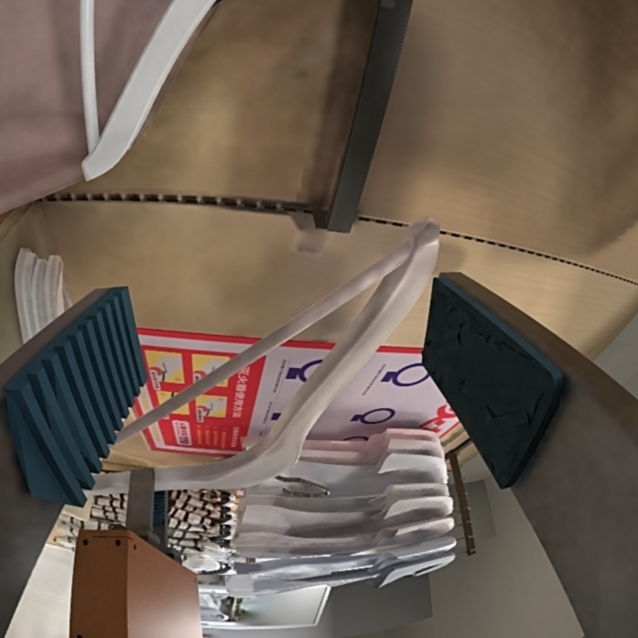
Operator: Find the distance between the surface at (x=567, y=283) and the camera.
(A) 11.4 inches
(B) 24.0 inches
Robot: (B)
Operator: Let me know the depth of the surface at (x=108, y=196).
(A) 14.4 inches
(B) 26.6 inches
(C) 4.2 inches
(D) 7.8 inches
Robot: (A)
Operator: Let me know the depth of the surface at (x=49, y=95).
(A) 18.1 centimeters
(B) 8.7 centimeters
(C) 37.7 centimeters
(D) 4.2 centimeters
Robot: (A)
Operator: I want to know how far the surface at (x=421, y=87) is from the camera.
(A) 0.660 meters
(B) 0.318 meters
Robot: (B)
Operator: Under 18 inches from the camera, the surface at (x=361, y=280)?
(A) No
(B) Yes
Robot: (B)
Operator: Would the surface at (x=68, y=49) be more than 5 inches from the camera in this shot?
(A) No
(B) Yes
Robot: (B)
